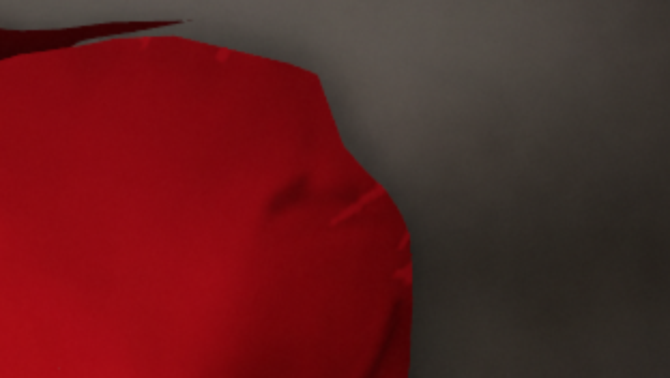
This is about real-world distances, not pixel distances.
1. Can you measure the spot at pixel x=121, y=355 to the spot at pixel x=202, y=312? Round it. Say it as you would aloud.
Two centimetres
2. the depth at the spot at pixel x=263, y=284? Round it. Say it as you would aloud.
Nine centimetres
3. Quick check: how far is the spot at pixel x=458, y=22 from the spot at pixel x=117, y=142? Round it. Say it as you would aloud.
Seven centimetres
